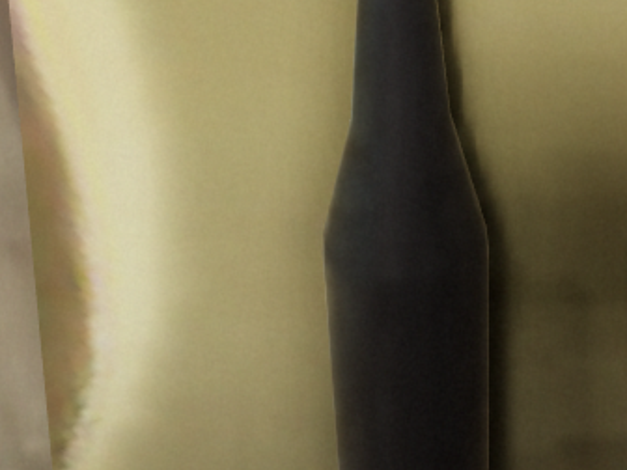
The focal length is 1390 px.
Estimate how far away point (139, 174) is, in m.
0.110
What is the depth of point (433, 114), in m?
0.098
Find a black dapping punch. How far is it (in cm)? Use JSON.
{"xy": [428, 317], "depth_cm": 10.3}
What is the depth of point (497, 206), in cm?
11.2
